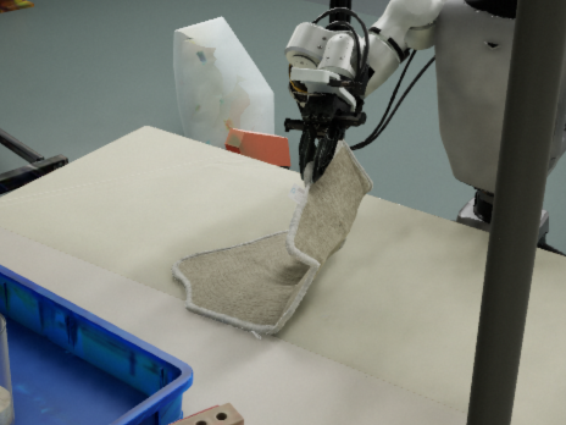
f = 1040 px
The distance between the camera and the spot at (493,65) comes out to 1.42 m.
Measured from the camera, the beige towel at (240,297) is 1.34 m away.
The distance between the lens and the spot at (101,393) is 1.18 m.
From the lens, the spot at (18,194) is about 1.60 m away.
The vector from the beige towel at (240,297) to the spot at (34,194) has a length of 0.44 m.
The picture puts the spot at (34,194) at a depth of 1.60 m.
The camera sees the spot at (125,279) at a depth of 1.40 m.
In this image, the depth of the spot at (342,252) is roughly 1.47 m.
